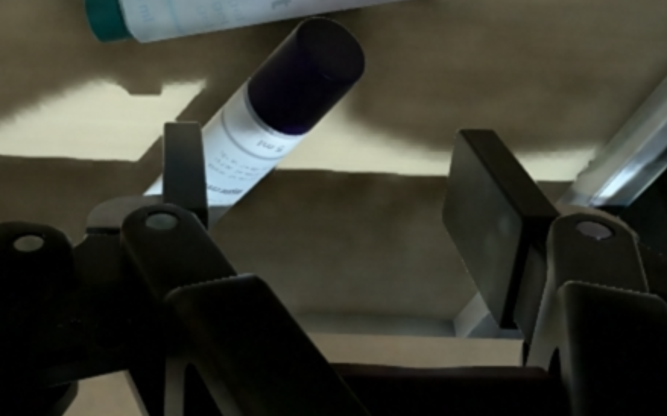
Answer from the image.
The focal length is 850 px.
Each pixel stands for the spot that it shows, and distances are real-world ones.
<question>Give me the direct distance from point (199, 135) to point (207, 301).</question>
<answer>That's roughly 0.063 meters.</answer>
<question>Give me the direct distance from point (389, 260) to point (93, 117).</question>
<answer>That's roughly 0.118 meters.</answer>
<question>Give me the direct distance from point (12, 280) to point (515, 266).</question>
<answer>That's roughly 0.079 meters.</answer>
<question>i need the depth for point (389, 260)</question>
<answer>The depth is 0.285 meters.</answer>
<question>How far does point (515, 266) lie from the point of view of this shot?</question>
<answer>Looks like 0.143 meters.</answer>
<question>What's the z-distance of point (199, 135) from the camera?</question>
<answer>Around 0.155 meters.</answer>
